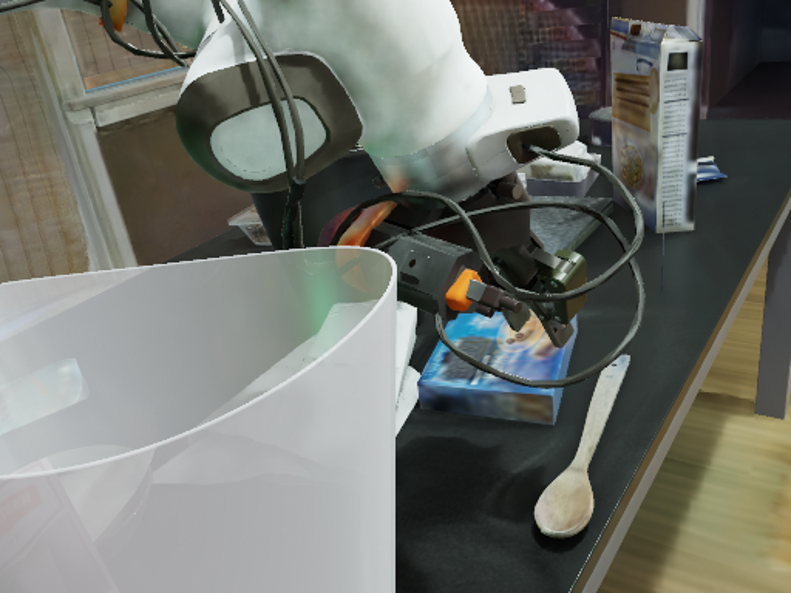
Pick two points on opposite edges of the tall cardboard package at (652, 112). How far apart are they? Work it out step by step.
True size ≈ 31.2 cm
Endpoints: (647, 226), (657, 23)
Apparent size = √((657 - 647)² + (226 - 23)²) = 203 px
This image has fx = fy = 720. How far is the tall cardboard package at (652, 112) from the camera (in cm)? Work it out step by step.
Distance from the camera = focal length × true size / apparent size = 720 × 31.2 / 203 = 110.7 cm
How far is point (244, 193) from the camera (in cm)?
223.8
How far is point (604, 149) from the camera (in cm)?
161.6
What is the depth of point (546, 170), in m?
1.355
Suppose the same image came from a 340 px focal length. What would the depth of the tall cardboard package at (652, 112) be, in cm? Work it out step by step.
Distance from the camera = focal length × true size / apparent size = 340 × 31.2 / 203 = 52.3 cm
